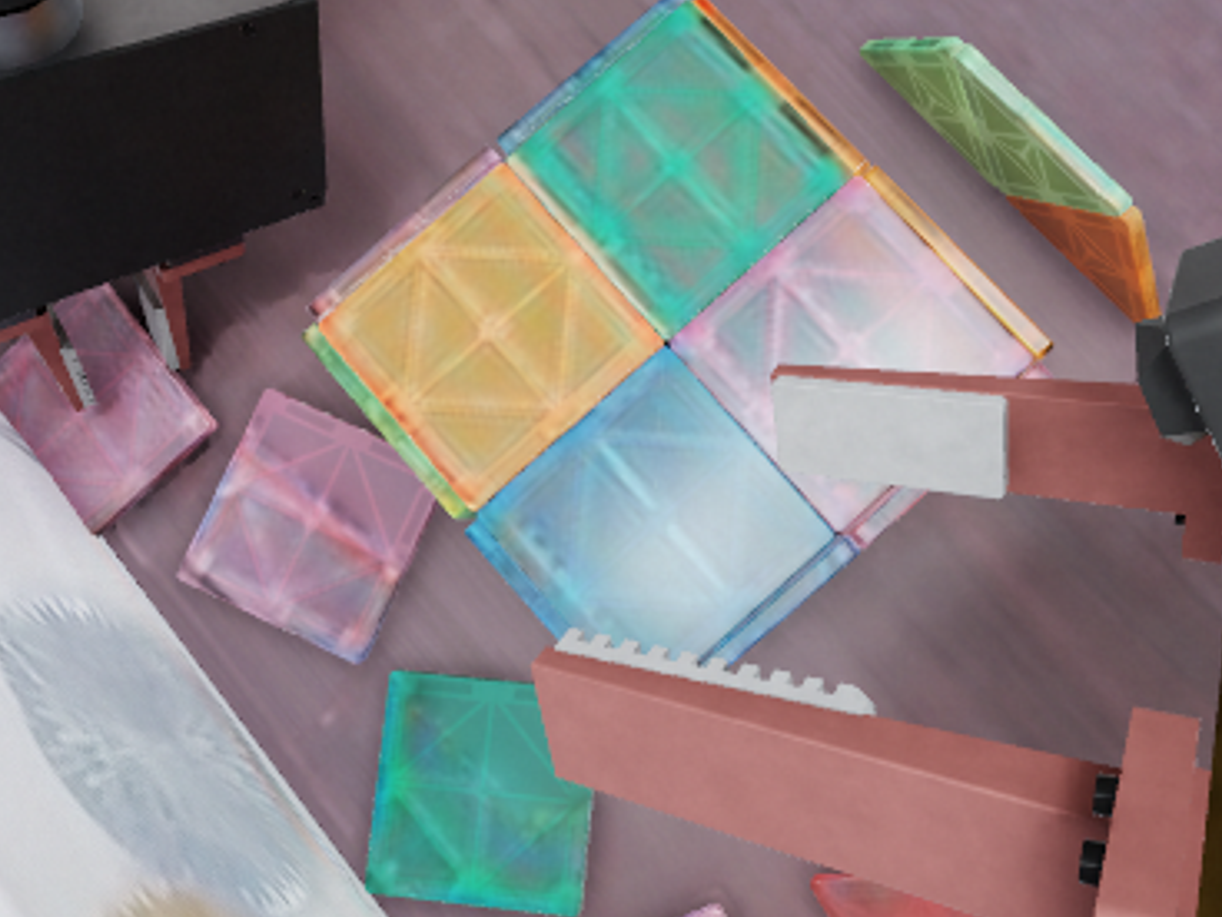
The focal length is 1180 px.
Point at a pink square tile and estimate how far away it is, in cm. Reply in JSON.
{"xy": [273, 549], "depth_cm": 42.0}
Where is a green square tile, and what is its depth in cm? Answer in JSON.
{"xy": [469, 785], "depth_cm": 40.5}
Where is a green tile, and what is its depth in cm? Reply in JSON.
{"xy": [934, 88], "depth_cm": 39.9}
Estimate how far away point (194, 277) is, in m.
0.441
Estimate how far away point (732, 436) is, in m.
0.341
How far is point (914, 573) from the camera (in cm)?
41.1
